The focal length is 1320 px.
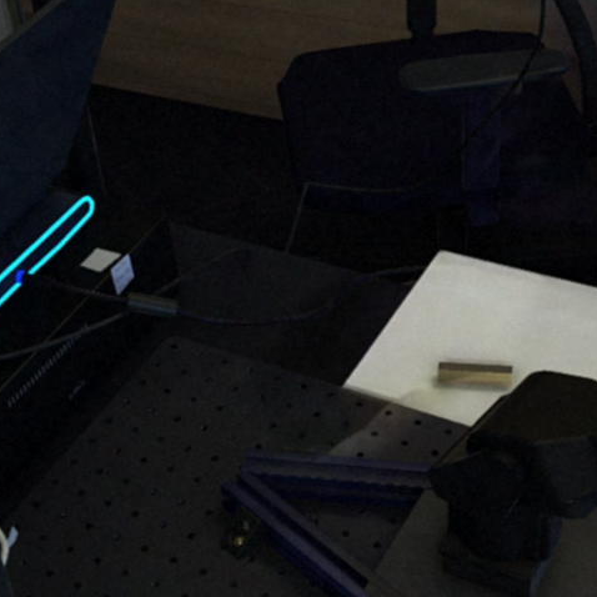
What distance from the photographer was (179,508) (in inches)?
39.20

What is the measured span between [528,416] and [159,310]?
38.6 cm

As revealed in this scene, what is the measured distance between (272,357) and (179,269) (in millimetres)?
162

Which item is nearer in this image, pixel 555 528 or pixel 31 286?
pixel 555 528

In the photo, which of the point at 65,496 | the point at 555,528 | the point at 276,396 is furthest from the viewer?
the point at 276,396

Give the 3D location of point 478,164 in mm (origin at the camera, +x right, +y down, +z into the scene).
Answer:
(270, -202, 2029)

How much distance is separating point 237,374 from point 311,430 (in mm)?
94

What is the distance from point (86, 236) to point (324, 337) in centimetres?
22.6

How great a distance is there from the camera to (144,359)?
3.789 ft

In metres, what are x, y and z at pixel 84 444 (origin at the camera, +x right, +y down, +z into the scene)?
(-0.173, 0.118, 1.057)

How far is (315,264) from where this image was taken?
1.239 metres

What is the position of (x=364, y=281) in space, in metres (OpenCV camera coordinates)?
(0.059, -0.015, 1.214)

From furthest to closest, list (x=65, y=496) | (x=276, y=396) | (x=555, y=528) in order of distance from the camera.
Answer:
(x=276, y=396)
(x=65, y=496)
(x=555, y=528)

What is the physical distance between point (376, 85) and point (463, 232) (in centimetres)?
31.9

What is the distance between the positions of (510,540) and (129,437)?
0.340 m

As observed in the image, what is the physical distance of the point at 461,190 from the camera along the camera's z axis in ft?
6.868

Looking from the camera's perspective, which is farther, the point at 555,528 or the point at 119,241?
the point at 119,241

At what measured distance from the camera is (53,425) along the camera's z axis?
108.2 centimetres

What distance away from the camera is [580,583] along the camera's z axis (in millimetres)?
889

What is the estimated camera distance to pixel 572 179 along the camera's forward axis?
2.105 m

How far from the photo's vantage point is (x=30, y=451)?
106.1 cm

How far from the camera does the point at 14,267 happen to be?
42.38 inches

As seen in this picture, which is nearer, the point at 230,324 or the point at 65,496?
the point at 65,496
